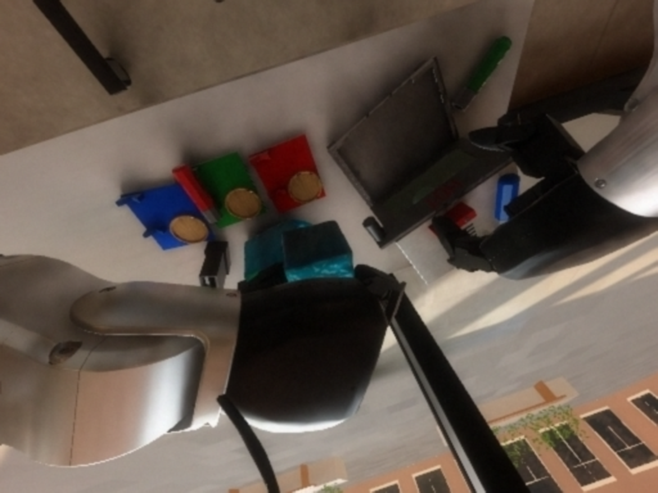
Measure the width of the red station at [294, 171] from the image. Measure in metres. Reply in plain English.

It's about 0.079 metres across.

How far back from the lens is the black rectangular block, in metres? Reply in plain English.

0.297 metres, roughly.

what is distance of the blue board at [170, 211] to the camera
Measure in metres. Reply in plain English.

Roughly 0.301 metres.

